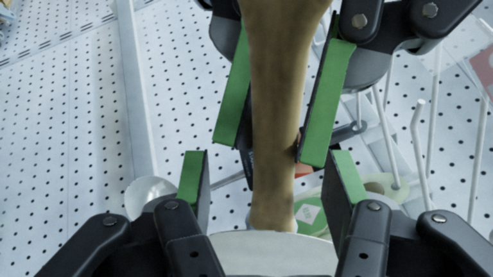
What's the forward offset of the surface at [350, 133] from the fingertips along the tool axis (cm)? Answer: 34.4 cm along the approach axis.
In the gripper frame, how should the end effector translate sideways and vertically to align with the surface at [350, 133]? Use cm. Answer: The gripper should go 11.7 cm to the right and 14.3 cm down.
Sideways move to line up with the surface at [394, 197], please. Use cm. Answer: That's 15.0 cm to the right.
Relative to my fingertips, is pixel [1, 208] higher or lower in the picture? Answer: In the picture, pixel [1, 208] appears lower than the fingertips.
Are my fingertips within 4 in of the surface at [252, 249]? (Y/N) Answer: Y
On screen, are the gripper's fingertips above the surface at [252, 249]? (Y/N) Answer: Y.
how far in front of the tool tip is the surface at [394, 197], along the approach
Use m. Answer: Roughly 0.259 m ahead of the tips.
